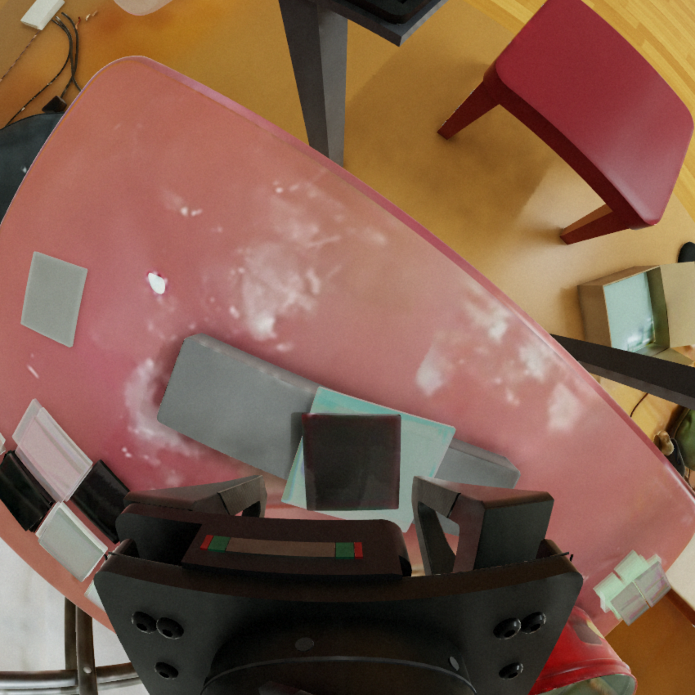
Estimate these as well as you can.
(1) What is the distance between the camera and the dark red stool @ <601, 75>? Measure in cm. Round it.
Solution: approx. 40 cm
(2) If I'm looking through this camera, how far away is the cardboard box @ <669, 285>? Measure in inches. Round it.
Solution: approx. 26 in
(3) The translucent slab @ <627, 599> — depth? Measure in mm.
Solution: approx. 215 mm
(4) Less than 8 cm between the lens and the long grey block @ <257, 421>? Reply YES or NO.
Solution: NO
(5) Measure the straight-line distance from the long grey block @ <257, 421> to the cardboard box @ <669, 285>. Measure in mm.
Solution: approx. 955 mm
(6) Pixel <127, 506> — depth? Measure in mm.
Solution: approx. 80 mm
